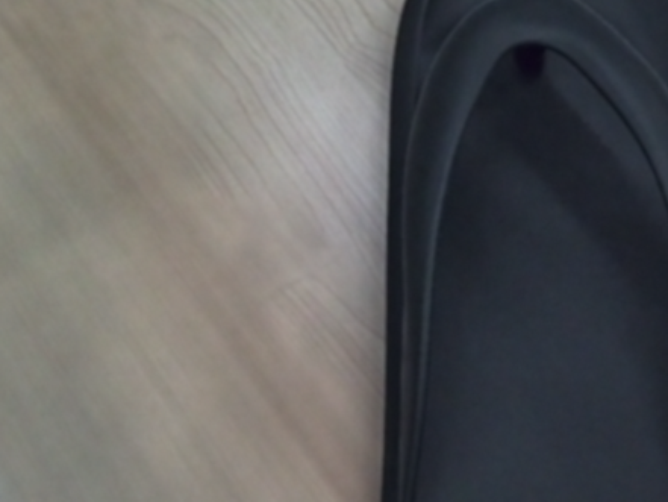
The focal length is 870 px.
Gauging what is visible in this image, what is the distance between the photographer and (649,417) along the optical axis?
0.234 metres

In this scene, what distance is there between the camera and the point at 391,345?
0.822ft

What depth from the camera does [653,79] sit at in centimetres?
23.8

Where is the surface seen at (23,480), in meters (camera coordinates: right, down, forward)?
(-0.091, 0.068, 0.272)

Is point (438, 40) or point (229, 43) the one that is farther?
point (229, 43)

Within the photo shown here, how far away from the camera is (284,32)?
1.085 ft

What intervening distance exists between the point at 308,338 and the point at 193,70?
0.113m

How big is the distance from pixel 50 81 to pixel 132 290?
0.091 meters

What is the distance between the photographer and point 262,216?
0.982 ft

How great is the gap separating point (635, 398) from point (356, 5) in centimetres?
18.0

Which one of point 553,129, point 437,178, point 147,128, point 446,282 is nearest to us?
point 437,178

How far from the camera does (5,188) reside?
31.6 cm

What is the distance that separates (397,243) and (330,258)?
0.035 metres

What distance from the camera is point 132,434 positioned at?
273 mm

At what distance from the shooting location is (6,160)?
32.1cm

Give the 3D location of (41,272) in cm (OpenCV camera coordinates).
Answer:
(-9.4, 0.7, 30.0)

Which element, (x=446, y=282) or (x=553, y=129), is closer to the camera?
(x=446, y=282)
